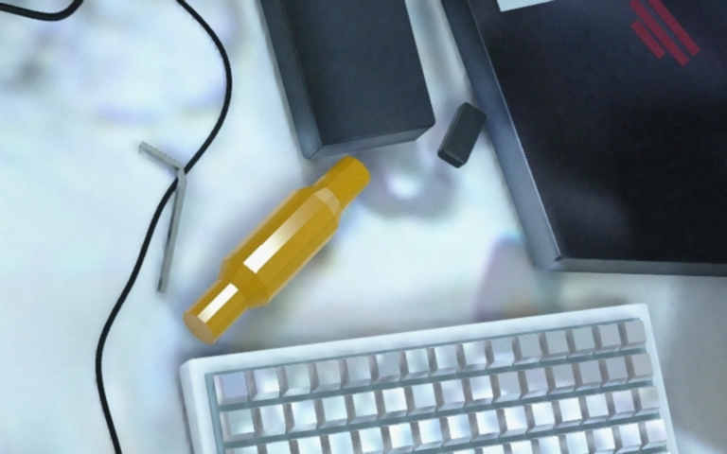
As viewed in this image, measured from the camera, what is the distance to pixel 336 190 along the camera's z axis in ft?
3.445

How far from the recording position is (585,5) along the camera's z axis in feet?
3.815

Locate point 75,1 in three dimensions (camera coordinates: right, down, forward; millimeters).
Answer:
(-164, -128, 1015)

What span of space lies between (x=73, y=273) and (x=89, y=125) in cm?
9.1

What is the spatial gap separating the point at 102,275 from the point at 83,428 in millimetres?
89

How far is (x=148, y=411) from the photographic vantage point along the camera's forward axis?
3.268 ft

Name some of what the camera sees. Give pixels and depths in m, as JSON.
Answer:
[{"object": "hex key", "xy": [177, 203], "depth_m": 1.035}, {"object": "golden-yellow faceted cylinder", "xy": [293, 235], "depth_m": 1.023}]

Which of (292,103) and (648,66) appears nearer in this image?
(292,103)

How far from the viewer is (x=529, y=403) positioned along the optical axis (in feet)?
3.517

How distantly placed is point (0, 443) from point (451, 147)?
13.14 inches

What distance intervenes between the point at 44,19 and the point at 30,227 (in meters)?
0.117

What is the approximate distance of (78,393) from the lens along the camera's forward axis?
3.227ft

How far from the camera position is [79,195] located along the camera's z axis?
40.09 inches

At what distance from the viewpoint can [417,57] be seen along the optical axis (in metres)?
1.102

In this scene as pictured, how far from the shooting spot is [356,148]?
3.569 feet

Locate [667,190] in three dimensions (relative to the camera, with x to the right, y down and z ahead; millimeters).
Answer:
(195, -23, 1145)
